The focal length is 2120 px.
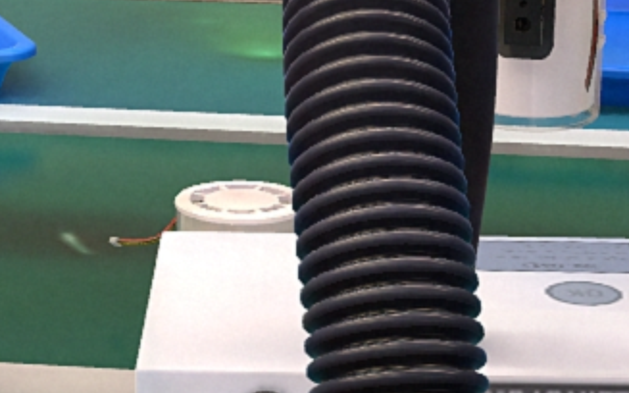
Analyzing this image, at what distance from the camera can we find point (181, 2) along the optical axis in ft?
5.249

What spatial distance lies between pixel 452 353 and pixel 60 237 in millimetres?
742

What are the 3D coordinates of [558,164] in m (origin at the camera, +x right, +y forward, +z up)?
(0.137, 1.201, 0.018)

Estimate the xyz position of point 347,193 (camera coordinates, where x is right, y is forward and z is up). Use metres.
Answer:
(0.005, 0.328, 0.000)

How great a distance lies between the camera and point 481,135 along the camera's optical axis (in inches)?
22.08

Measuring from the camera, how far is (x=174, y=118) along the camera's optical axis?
125.5 centimetres

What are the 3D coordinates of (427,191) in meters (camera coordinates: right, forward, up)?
(0.018, 0.330, 0.001)

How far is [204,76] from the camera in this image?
1.366m

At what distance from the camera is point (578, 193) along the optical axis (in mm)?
1145

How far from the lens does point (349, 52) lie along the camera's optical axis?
0.340 m

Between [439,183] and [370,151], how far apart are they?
12mm

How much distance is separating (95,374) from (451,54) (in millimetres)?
517

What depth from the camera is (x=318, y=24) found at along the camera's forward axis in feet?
1.127

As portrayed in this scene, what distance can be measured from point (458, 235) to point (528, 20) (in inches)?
19.17

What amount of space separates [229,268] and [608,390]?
0.447 ft

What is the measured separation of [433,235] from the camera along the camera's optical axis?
0.326m

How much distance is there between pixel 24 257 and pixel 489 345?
18.33 inches

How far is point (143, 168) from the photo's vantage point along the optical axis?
3.858 ft
